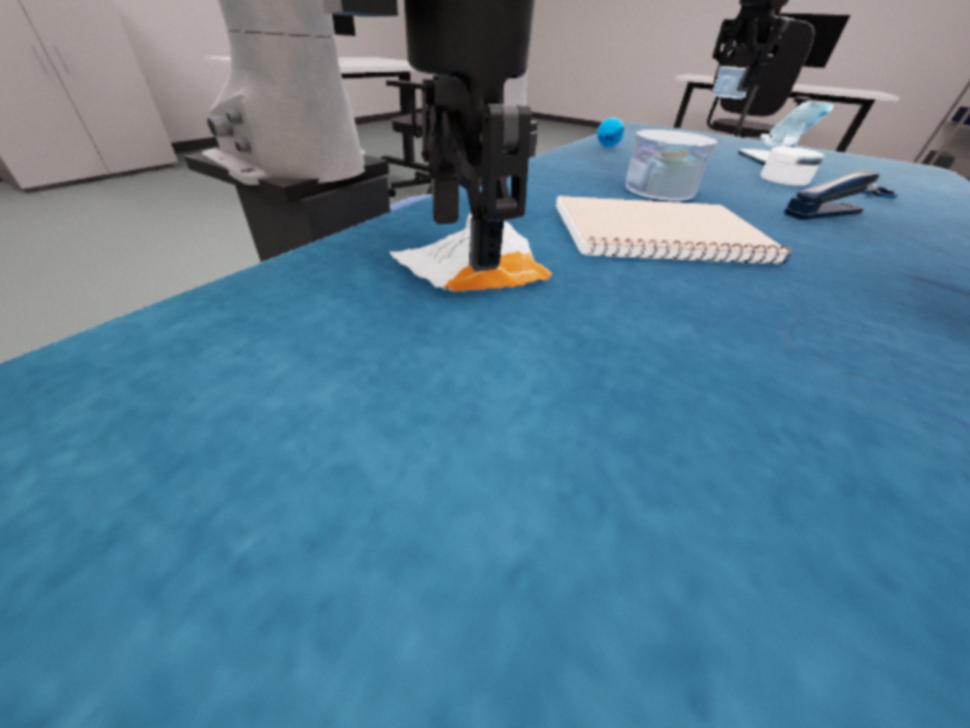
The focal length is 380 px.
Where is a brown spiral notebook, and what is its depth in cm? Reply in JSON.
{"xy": [612, 233], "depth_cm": 38.6}
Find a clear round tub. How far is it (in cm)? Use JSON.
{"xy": [653, 184], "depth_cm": 51.5}
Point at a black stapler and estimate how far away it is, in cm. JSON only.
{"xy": [812, 197], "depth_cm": 47.3}
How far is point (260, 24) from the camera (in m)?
0.382
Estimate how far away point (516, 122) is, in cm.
20.6
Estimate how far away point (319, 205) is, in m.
0.469
